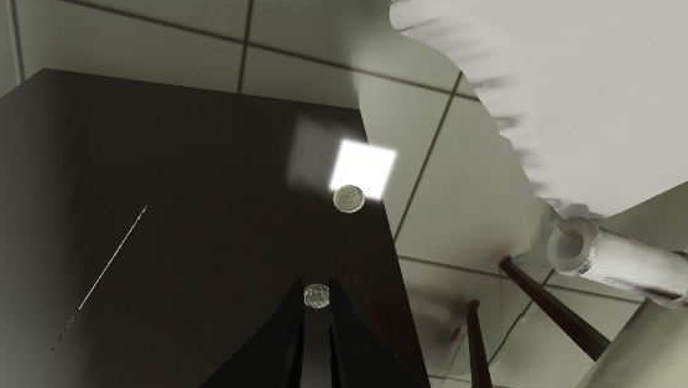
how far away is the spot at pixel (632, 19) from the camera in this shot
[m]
0.114 m
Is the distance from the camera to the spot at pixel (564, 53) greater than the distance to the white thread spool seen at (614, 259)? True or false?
False
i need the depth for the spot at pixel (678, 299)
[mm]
154 mm
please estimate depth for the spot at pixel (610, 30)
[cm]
11.6 cm
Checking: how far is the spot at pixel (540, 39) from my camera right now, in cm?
11.6 cm
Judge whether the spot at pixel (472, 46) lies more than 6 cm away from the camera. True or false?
True
